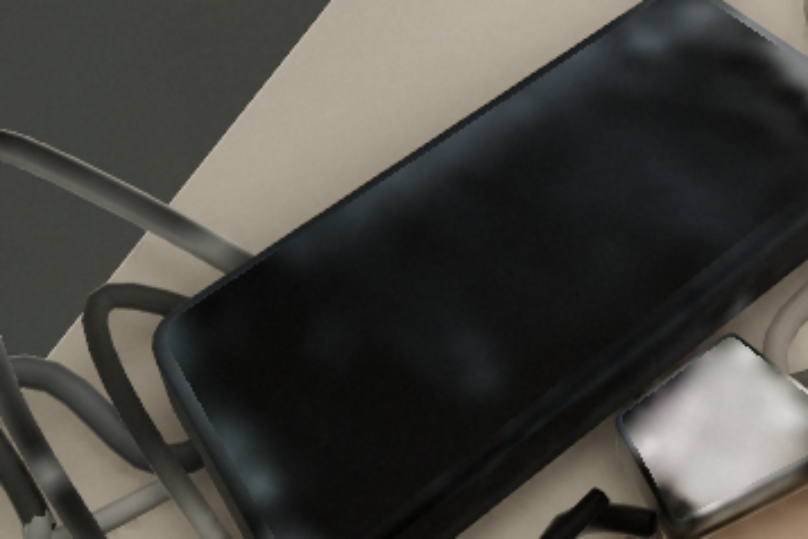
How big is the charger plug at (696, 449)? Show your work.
Real size ≈ 5.9 cm
Opposite edges: (635, 484), (807, 389)
Apparent size = √((807 − 635)² + (484 − 389)²) = 196 px
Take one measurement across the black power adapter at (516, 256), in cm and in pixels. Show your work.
Real size ≈ 9.9 cm
Opposite edges: (436, 136), (617, 407)
Apparent size = √((617 − 436)² + (407 − 136)²) = 326 px
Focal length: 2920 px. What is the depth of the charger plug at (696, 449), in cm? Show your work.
Depth = focal length × real size ÷ apparent size = 2920 × 5.9 ÷ 196 = 87.9 cm
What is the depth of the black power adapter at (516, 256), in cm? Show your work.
Depth = focal length × real size ÷ apparent size = 2920 × 9.9 ÷ 326 = 88.7 cm
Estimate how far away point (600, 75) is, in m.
0.89
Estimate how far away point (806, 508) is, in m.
0.88
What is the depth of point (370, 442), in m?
0.84
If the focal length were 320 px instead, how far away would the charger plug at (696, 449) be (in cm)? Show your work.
Depth = focal length × real size ÷ apparent size = 320 × 5.9 ÷ 196 = 9.6 cm
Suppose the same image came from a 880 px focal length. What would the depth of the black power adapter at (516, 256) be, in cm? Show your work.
Depth = focal length × real size ÷ apparent size = 880 × 9.9 ÷ 326 = 26.7 cm
